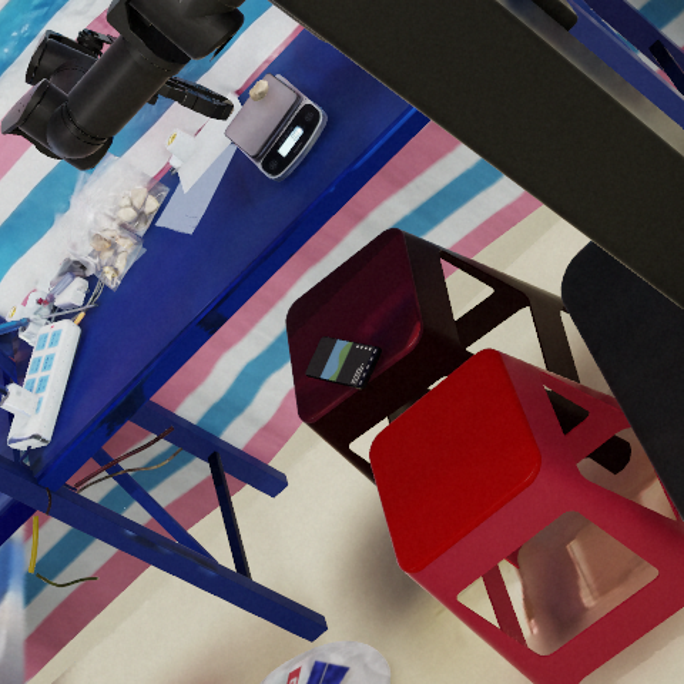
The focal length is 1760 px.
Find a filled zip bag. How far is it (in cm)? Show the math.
Pixel: (131, 193)
Opposite edges: (89, 176), (155, 214)
Size in the image = sqrt((155 - 89)**2 + (214 - 176)**2) = 76 px
Real size ~ 13.7 cm
Depth = focal length * real size / size in the image = 1760 * 13.7 / 76 = 317.3 cm
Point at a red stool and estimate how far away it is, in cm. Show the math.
Pixel: (483, 483)
Opposite edges: (436, 385), (627, 646)
Size in the image = sqrt((627 - 436)**2 + (646 - 385)**2) = 323 px
Real size ~ 48.9 cm
Depth = focal length * real size / size in the image = 1760 * 48.9 / 323 = 266.5 cm
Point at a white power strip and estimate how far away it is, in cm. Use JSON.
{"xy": [37, 429], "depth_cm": 296.3}
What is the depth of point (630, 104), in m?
2.098
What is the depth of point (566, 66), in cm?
198.8
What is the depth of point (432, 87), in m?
1.967
